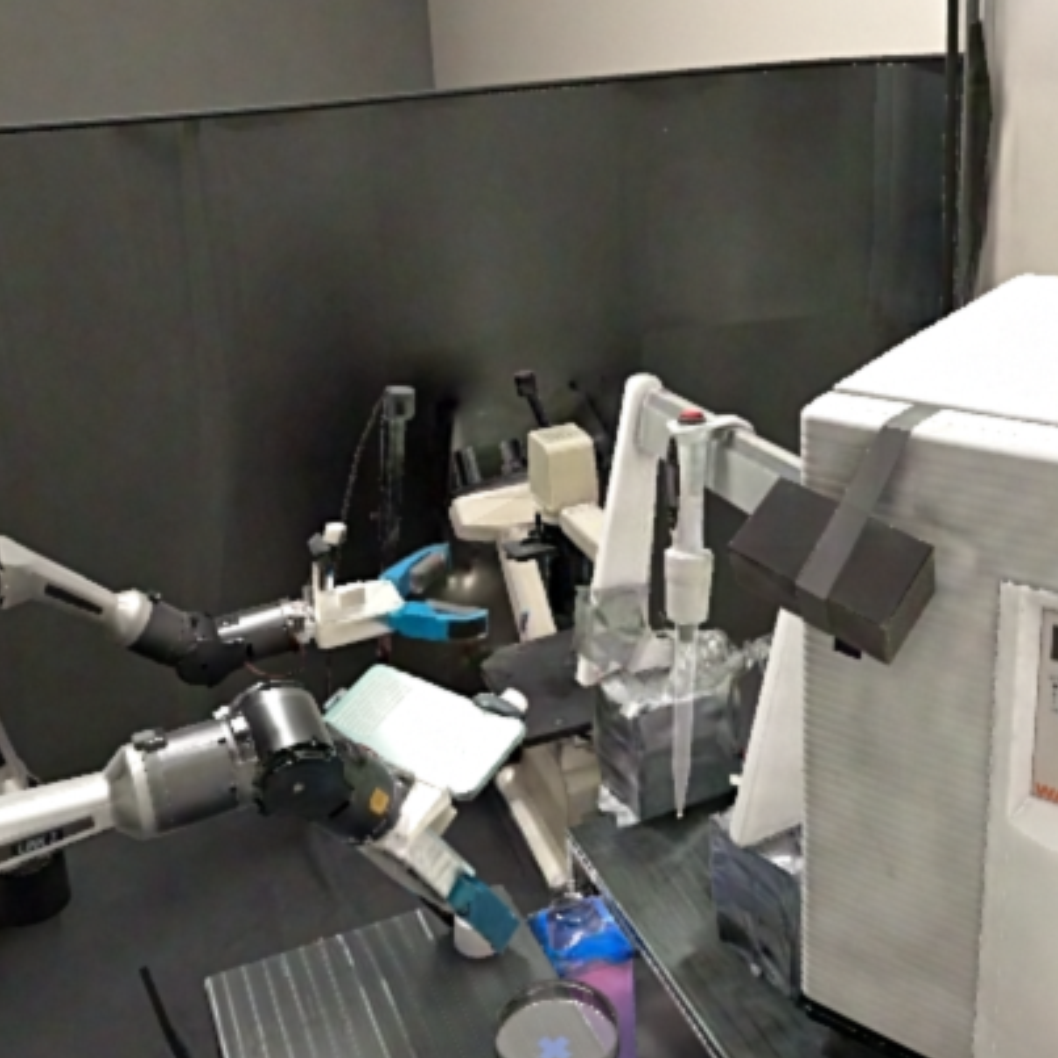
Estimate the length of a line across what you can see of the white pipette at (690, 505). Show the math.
Actual size ≈ 14.8 cm
Opposite edges: (666, 595), (714, 417)
Apparent size = sqrt((714 - 666)^2 + (595 - 417)^2) = 184 px
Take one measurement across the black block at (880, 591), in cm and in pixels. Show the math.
Actual size ≈ 7.2 cm
Opposite edges: (853, 645), (911, 535)
Apparent size = sqrt((911 - 853)^2 + (645 - 535)^2) = 124 px
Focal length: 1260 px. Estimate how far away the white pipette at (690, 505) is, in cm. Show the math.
Depth = focal length * actual size / apparent size = 1260 * 14.8 / 184 = 101.3 cm
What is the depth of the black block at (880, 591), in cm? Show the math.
Depth = focal length * actual size / apparent size = 1260 * 7.2 / 124 = 73.2 cm
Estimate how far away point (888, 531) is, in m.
0.69
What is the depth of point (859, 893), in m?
0.82
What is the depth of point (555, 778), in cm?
130.0
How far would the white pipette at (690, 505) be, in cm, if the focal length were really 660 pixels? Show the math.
Depth = focal length * actual size / apparent size = 660 * 14.8 / 184 = 53.1 cm
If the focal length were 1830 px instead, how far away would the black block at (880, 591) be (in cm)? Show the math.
Depth = focal length * actual size / apparent size = 1830 * 7.2 / 124 = 106.3 cm
